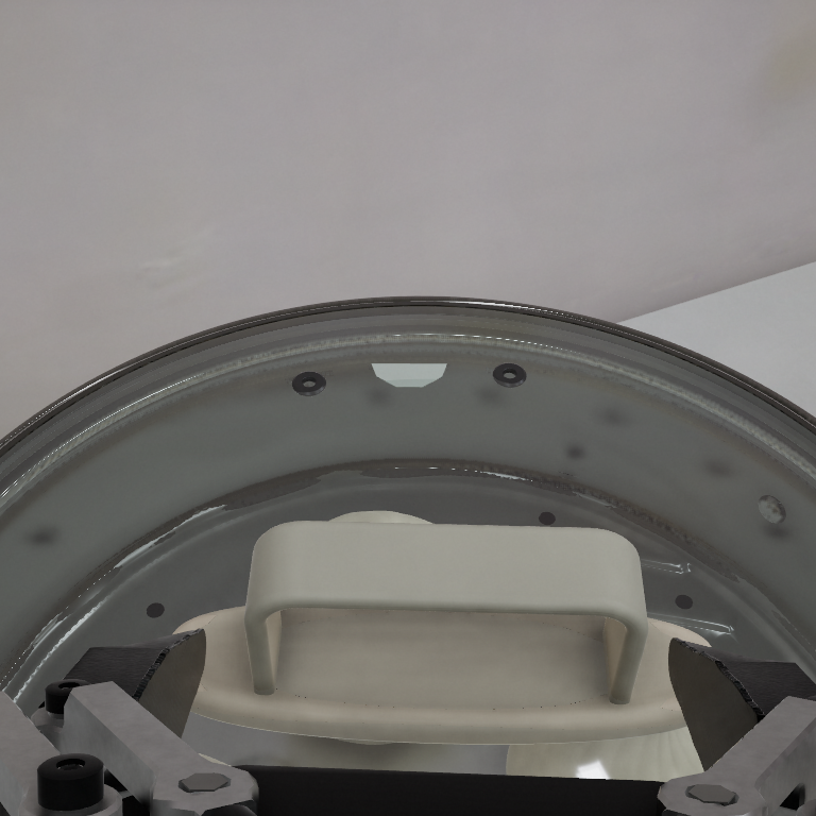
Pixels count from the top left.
lateral correction for the spot at pixel column 258, row 649 ... Left
planar TCP move to the spot at pixel column 253, row 39 ... Left 7.2 centimeters, up 16.6 centimeters
fingertip move to the spot at pixel column 171, row 19 ... Left 10.2 centimeters, up 17.0 centimeters, forward 28.3 centimeters
the spot at pixel column 253, row 39 distance from lens ... 52.4 centimeters
